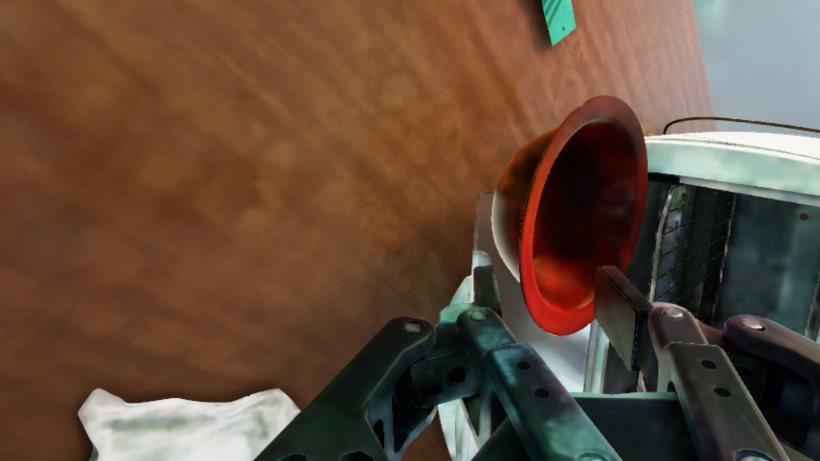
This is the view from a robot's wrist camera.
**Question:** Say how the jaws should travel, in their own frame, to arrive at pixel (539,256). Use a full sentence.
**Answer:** Using the gripper's own axes, the move from the fingertips to pixel (539,256) is 1.0 inches to the right, 1.4 inches down and 5.1 inches forward.

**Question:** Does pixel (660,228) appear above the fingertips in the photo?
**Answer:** Yes.

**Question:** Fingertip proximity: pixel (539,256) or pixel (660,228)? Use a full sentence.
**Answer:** The hand is nearer to either pixel (539,256) or pixel (660,228), and that one is pixel (539,256).

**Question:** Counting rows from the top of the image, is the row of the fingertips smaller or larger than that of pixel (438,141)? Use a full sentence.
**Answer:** The row number is larger for the fingertips.

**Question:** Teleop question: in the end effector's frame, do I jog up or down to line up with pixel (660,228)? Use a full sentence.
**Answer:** To aim directly at pixel (660,228), the end effector must shift, in its own frame, down.

